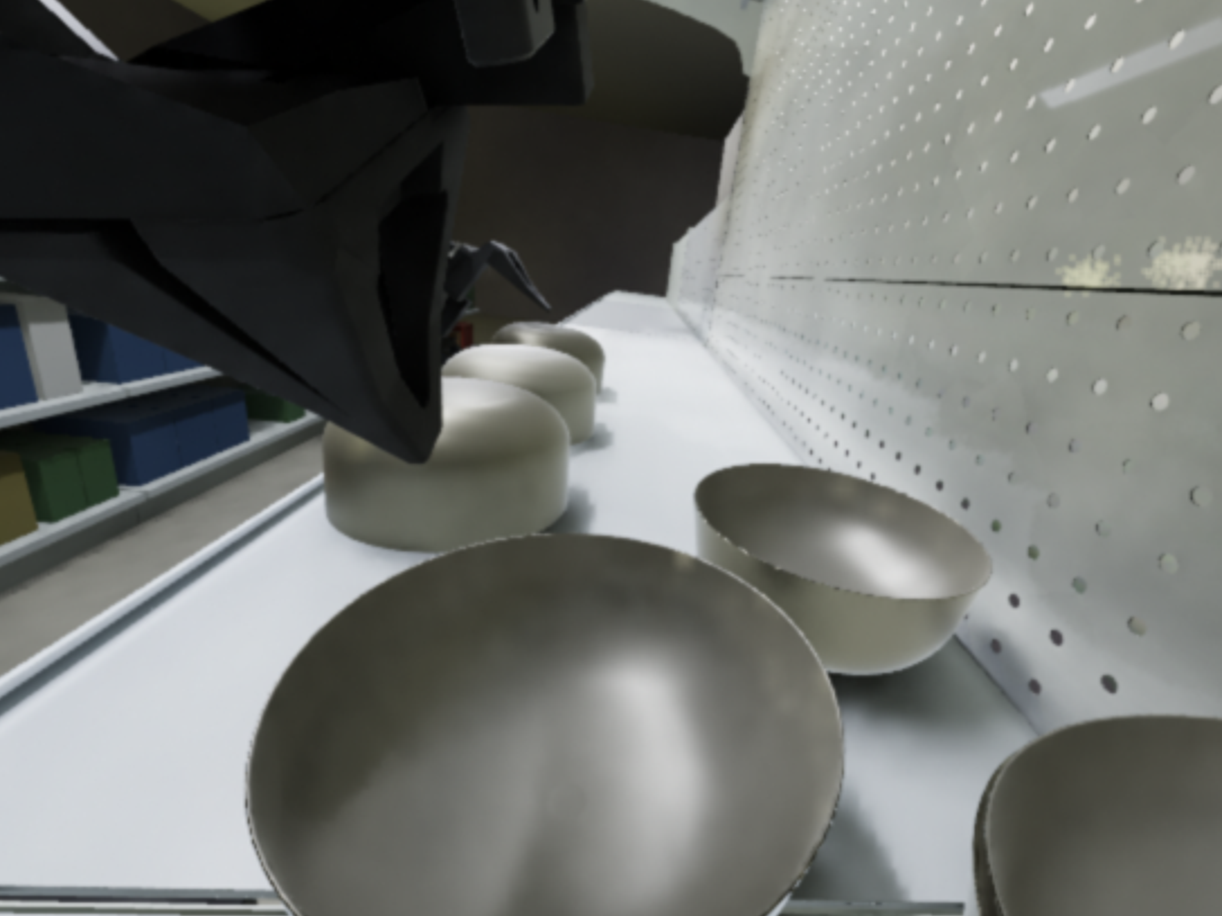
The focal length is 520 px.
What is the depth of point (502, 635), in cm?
17.0
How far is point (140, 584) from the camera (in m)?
1.451
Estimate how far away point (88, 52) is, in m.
0.468
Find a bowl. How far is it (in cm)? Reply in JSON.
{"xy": [615, 775], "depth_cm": 14.7}
